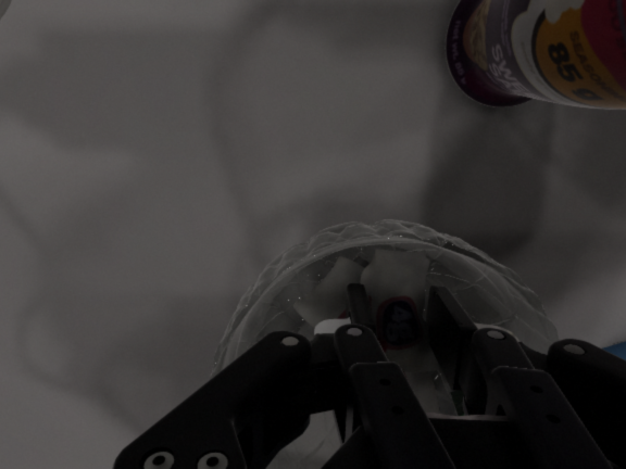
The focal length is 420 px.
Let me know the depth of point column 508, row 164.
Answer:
About 0.180 m.
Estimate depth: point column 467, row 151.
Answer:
About 0.178 m.
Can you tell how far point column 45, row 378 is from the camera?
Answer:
About 0.202 m.
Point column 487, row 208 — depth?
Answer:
About 0.186 m.
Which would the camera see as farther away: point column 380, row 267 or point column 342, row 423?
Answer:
Point column 380, row 267.
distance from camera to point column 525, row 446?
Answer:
About 0.079 m.
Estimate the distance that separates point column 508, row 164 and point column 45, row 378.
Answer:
About 0.236 m.
